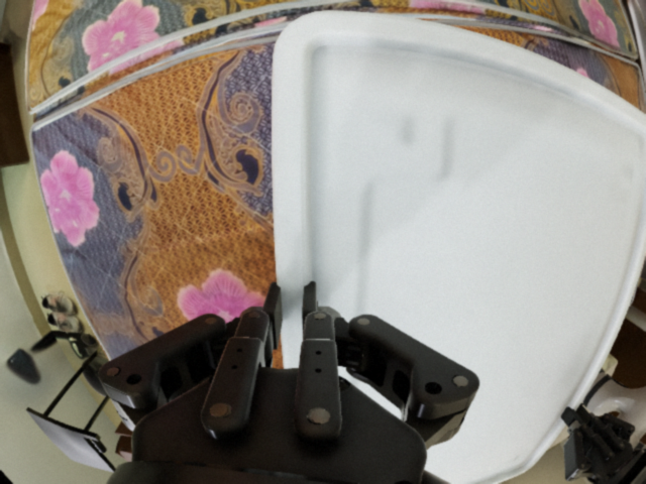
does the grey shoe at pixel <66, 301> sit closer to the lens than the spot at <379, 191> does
no
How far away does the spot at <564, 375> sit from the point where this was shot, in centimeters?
20.5 centimeters.
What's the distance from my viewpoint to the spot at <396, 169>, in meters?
It's about 0.145 meters away.
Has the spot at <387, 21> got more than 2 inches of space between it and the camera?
yes
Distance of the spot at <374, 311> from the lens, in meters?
0.169 meters from the camera.
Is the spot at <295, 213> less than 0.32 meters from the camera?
yes
